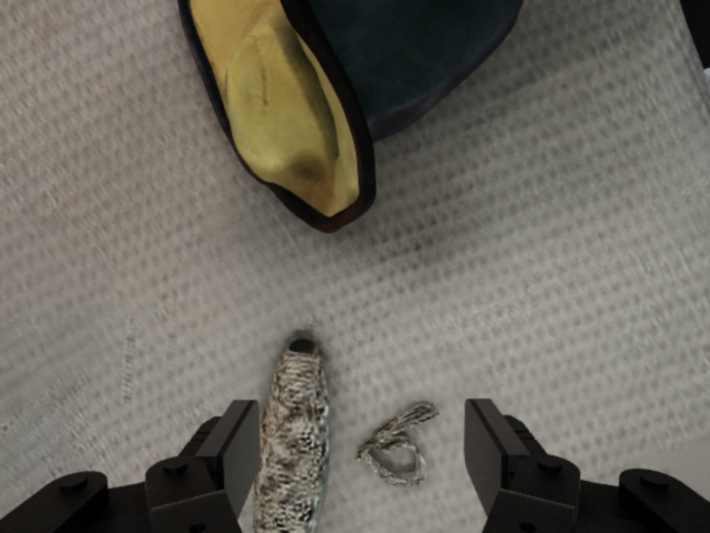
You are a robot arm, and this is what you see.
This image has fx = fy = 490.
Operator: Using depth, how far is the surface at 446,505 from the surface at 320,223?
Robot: My estimate is 20.5 centimetres.
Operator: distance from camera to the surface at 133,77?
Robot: Somewhere near 29.1 centimetres.
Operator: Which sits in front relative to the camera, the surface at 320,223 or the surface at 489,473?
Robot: Pretty sure it's the surface at 489,473.
